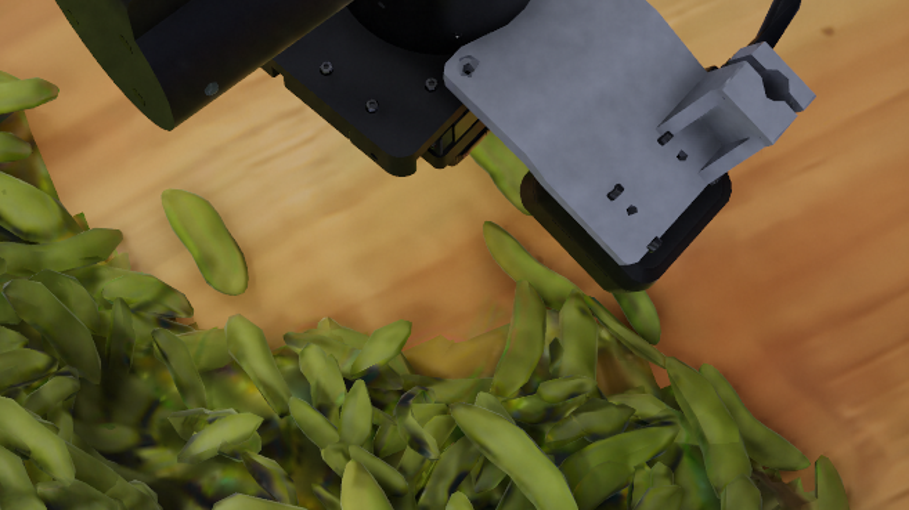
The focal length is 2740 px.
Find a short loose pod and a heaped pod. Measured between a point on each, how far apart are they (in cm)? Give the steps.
Short loose pod: at (216, 248), depth ~ 80.9 cm
Heaped pod: at (548, 489), depth ~ 73.6 cm
Offset in the image plane ~ 11.2 cm
Depth offset = 80.9 - 73.6 = 7.3 cm
Distance = sqrt(offset in the image plane**2 + depth offset**2) = sqrt(11.2**2 + 7.3**2) = 13.4 cm
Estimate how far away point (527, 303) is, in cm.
79.1
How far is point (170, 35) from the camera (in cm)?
59.6
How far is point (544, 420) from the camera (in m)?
0.77
